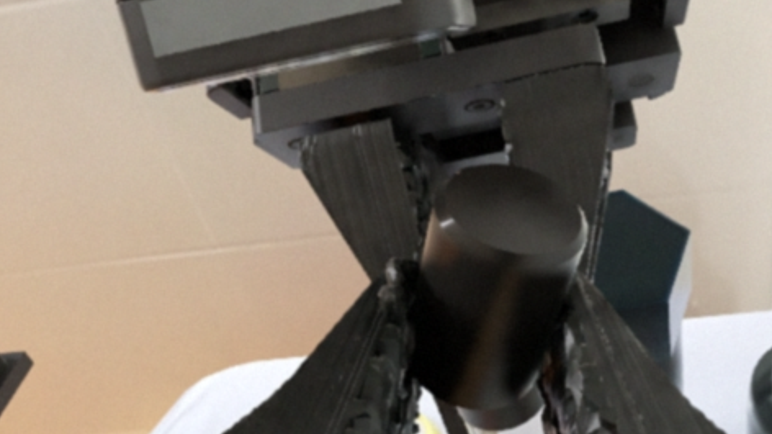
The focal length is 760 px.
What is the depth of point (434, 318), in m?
0.09
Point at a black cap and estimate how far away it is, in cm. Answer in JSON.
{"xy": [488, 310], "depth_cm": 8.3}
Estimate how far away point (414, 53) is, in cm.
14.9
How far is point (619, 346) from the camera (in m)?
0.08
